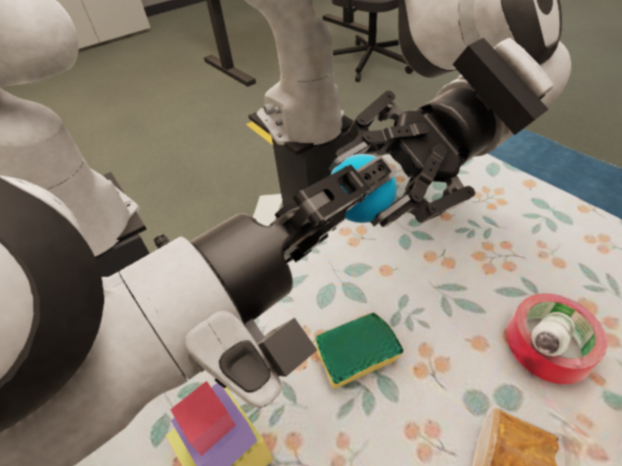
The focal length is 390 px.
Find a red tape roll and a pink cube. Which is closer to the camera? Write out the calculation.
Red tape roll: at (524, 349), depth ≈ 47.2 cm
Pink cube: at (198, 408), depth ≈ 32.3 cm
Comparison: 32.3 < 47.2
Closer to the camera: pink cube
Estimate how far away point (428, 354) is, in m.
0.505
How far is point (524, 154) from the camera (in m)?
0.797
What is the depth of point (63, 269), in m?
0.141
